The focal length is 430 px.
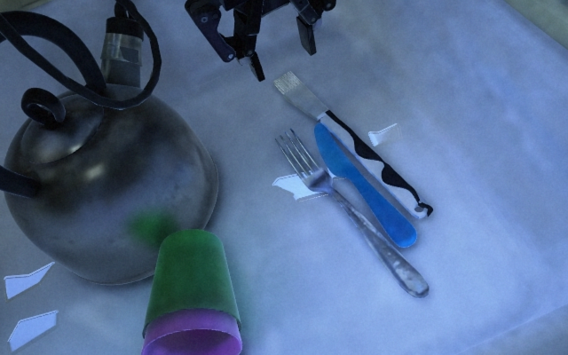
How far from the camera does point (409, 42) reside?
43.5cm

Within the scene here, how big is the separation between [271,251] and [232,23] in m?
0.290

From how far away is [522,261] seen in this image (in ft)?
1.155

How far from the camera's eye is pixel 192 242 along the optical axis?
37.2 cm

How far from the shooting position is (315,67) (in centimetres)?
54.2

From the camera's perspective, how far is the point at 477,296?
0.350m

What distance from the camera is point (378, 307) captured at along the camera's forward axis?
363mm

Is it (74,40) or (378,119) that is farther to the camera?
(378,119)

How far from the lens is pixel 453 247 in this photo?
0.377 m

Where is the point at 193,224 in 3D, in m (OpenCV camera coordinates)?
(-0.089, 0.046, 0.424)

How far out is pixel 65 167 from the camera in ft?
1.162

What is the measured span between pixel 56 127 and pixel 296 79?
27.3 cm

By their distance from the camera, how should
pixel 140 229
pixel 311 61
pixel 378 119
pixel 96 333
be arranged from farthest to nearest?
pixel 311 61
pixel 378 119
pixel 96 333
pixel 140 229

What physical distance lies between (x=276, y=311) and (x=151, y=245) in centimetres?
12.8

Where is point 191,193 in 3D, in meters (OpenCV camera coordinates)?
(-0.088, 0.015, 0.410)

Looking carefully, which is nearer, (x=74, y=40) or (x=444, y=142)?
(x=74, y=40)

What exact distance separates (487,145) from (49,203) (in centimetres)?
36.6
